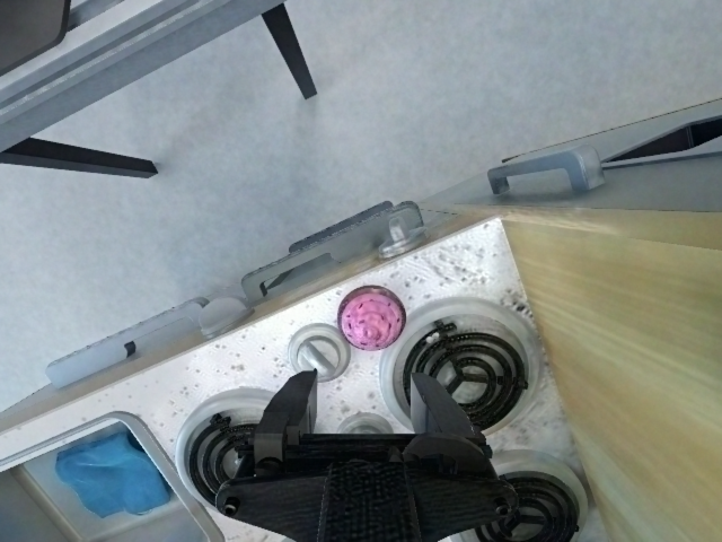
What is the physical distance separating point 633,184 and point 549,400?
19.4 cm

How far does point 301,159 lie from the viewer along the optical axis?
80.7cm

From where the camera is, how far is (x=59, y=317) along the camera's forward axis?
89.6 cm

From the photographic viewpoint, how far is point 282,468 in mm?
117

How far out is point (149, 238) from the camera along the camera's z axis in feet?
2.78

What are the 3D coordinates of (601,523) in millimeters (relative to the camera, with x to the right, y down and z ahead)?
(243, 255, 314)

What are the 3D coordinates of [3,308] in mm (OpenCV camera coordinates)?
(-1020, 108, 888)

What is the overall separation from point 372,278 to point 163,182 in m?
0.81

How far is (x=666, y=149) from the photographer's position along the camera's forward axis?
272 mm

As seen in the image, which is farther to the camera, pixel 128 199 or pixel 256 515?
pixel 128 199

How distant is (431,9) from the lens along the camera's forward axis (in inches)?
28.97

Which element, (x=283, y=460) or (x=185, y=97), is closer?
(x=283, y=460)

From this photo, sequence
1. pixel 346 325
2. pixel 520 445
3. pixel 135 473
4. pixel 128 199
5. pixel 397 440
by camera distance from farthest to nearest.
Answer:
pixel 128 199 > pixel 135 473 > pixel 520 445 > pixel 346 325 > pixel 397 440

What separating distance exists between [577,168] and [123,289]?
106.3cm

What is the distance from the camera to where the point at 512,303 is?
10.28 inches

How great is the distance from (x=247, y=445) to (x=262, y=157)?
0.80 m

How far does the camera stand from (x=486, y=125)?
2.604ft
